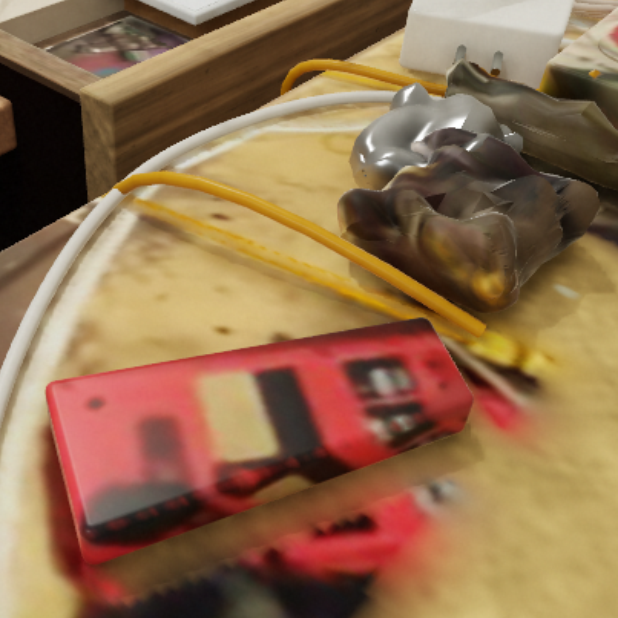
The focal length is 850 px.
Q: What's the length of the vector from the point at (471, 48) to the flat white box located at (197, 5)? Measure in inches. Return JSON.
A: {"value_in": 5.3}
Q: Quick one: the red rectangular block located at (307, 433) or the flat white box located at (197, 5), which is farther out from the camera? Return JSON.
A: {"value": "flat white box"}
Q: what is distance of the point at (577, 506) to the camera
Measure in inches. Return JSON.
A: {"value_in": 8.8}
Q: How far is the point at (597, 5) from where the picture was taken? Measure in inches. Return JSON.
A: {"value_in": 18.2}
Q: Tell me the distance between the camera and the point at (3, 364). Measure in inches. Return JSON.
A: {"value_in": 9.0}
